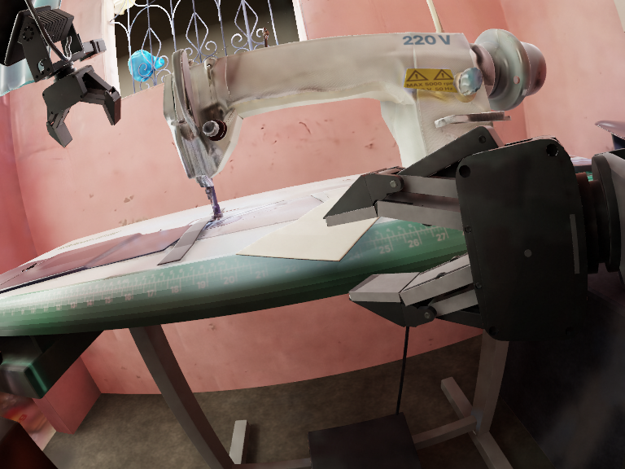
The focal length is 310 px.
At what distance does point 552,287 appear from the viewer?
87 mm

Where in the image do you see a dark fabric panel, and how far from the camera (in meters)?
[80,256], 0.366 meters

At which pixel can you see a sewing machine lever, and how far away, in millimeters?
[495, 116], 329 millimeters

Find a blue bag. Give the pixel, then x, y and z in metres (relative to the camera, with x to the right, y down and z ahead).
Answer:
(139,57), at (-0.597, -0.611, 0.814)

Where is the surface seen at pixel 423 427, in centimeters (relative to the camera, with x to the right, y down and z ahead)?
(33.7, 58.7, 75.7)

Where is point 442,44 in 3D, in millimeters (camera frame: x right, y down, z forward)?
(174, -255, 330)

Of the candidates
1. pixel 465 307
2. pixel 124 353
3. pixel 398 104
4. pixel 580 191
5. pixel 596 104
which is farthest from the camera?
pixel 124 353

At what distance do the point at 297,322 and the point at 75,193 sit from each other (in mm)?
941

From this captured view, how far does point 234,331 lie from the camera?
103.0cm

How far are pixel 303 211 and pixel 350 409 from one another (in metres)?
0.828

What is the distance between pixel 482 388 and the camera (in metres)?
0.606

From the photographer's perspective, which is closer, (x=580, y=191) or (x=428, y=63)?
(x=580, y=191)

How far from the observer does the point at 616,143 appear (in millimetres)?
289

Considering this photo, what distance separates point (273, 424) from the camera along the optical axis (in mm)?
892

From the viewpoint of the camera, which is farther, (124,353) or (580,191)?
(124,353)

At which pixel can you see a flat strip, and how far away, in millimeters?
(185, 239), 323 millimeters

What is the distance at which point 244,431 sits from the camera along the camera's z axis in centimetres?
82.9

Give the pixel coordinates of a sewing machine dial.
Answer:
(466, 94)

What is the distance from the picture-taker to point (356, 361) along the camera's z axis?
43.02 inches

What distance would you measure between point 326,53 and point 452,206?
300mm

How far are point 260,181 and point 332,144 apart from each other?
244 millimetres

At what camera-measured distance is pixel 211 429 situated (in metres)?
0.611

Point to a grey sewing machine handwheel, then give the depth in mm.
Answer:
(512,67), 331 mm
